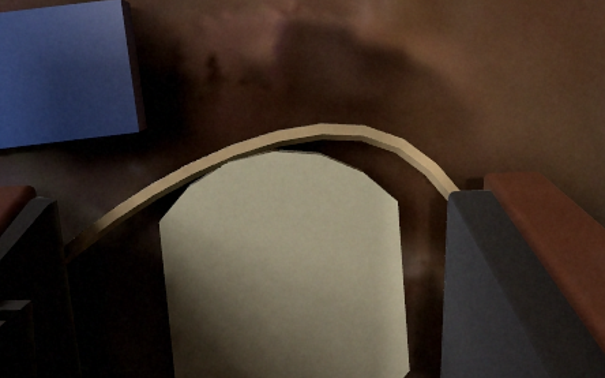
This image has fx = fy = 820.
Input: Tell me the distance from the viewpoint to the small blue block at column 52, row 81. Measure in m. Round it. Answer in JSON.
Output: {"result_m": 0.06}
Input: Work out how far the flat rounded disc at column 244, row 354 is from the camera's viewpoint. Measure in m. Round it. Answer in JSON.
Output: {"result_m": 0.07}
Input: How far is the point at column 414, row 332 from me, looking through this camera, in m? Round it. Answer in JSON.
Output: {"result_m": 0.07}
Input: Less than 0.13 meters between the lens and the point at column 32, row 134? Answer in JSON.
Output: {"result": true}
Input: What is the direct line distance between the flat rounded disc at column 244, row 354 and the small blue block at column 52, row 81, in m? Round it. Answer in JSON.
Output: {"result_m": 0.03}
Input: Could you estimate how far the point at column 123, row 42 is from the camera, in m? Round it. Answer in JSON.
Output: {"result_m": 0.06}
